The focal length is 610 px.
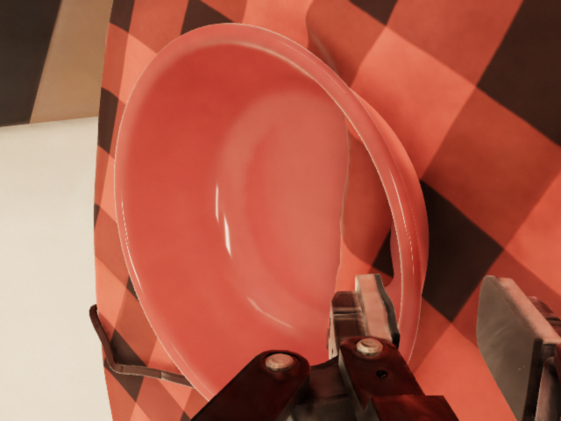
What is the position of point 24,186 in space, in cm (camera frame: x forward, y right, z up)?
(78.5, -32.9, 3.1)

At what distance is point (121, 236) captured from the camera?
0.285 m

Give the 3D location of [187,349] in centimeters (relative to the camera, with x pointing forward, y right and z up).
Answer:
(27.9, -4.3, -6.3)

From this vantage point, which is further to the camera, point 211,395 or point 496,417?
point 211,395

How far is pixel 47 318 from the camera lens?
68.6 centimetres

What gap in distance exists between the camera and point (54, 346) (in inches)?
26.34

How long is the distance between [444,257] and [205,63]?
4.71 inches

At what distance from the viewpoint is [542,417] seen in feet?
0.415

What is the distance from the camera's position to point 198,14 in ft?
0.982

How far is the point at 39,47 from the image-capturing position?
2.454ft

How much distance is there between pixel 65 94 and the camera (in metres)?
0.835

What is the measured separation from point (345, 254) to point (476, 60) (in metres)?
0.089

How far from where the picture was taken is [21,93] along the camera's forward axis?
30.99 inches

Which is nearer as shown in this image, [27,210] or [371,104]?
[371,104]

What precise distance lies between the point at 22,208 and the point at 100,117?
1.446ft

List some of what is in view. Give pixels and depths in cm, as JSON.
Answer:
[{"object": "power cord", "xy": [115, 367], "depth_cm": 42.0}]

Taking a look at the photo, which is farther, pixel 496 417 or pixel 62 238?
pixel 62 238

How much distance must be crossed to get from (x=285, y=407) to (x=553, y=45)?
14.8 cm
